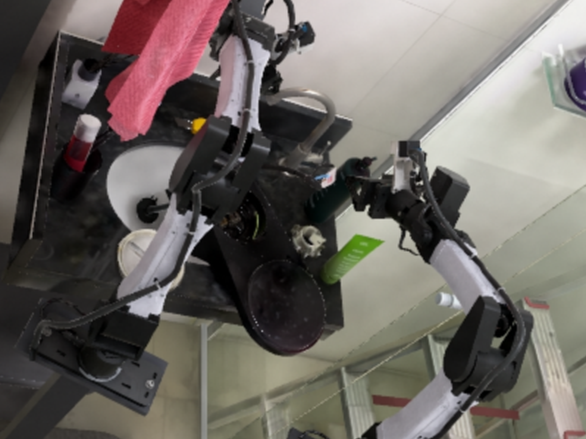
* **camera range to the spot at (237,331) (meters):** 2.8
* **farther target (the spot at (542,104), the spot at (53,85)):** spot at (542,104)
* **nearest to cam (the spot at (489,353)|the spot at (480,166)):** spot at (489,353)
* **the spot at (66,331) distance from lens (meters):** 1.5
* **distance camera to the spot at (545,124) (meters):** 2.0
